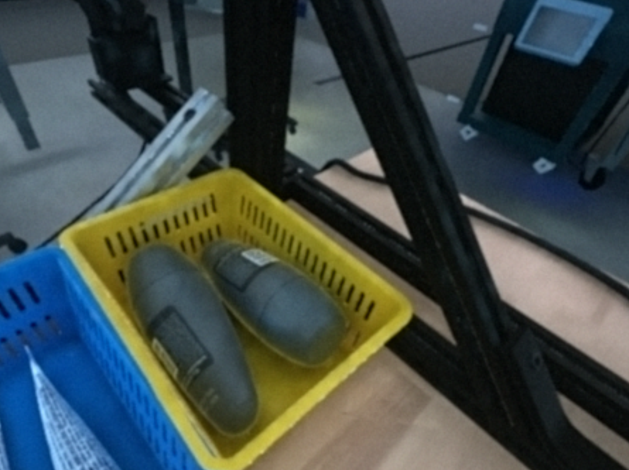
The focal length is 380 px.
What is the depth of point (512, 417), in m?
0.179
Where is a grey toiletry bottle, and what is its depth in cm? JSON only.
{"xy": [290, 309], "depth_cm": 18.8}
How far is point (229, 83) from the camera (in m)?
0.232
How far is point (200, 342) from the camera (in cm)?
17.8
